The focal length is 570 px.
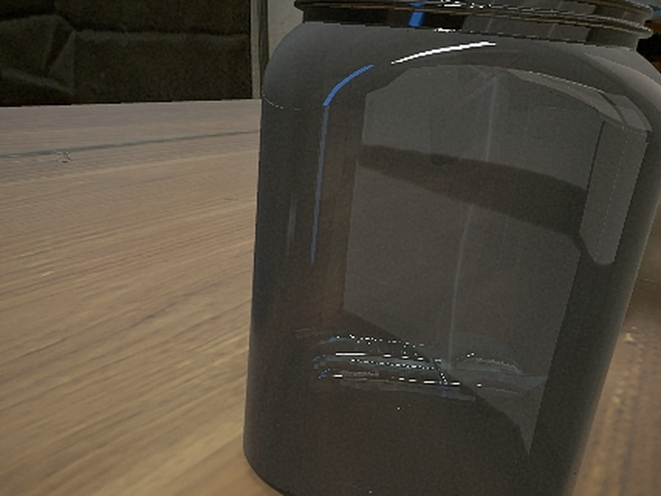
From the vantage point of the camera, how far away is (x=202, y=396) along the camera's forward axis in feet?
0.567

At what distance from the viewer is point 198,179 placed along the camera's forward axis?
427mm

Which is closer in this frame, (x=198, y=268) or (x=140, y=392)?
(x=140, y=392)

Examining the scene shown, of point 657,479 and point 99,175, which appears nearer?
point 657,479

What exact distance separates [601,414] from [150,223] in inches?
9.48

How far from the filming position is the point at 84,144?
505 millimetres

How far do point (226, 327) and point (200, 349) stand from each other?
0.018m

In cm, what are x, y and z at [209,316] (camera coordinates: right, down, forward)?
(-4.7, 2.7, 22.1)

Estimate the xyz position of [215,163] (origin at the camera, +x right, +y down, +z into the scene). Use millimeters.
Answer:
(-98, -72, 483)

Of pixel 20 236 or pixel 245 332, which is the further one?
pixel 20 236

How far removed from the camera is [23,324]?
202 mm

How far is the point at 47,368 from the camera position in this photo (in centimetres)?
17.8

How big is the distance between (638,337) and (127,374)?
20.4cm

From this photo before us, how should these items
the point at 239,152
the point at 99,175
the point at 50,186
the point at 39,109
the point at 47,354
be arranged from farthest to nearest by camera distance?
the point at 39,109
the point at 239,152
the point at 99,175
the point at 50,186
the point at 47,354

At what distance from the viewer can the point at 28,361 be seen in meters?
0.180

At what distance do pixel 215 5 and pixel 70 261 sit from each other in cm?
81.0

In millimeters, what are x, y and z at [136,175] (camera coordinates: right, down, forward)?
(-143, -53, 418)

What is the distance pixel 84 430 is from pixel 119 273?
0.109 meters

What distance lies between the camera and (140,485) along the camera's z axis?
0.448 ft

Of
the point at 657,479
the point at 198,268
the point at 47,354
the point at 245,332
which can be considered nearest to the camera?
the point at 657,479

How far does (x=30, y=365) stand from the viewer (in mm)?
179

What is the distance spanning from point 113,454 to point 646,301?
25.1 cm

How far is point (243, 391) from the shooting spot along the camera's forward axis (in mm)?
177
